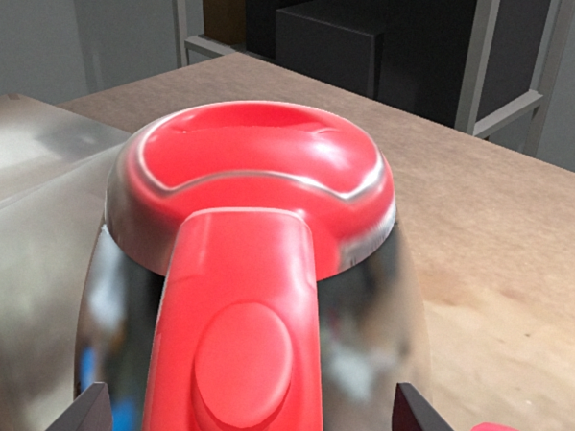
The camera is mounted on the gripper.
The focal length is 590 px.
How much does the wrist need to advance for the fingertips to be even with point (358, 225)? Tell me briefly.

44 mm in the pointing direction.

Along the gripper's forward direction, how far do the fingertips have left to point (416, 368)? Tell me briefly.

Approximately 48 mm.

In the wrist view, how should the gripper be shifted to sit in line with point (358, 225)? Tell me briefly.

Shift 29 mm to the right and 20 mm up.

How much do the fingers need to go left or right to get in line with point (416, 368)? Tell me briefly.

Probably 53 mm to the right.

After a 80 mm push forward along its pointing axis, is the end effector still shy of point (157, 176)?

No.

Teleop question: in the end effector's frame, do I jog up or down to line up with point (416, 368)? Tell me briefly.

Shift down.

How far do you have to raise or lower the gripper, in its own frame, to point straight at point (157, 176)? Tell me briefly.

Nudge it 29 mm up.

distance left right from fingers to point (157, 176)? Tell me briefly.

Probably 28 mm to the left.

